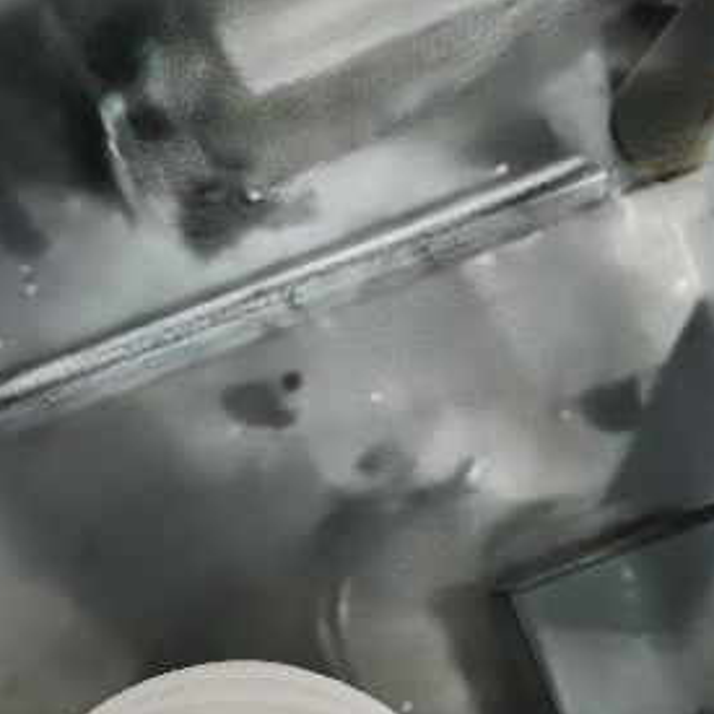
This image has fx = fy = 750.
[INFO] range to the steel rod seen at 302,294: 21.0 cm
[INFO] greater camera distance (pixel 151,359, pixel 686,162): Pixel 686,162
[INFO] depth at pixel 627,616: 19.0 cm
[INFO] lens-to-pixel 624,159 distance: 24.5 cm
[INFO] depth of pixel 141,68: 21.0 cm
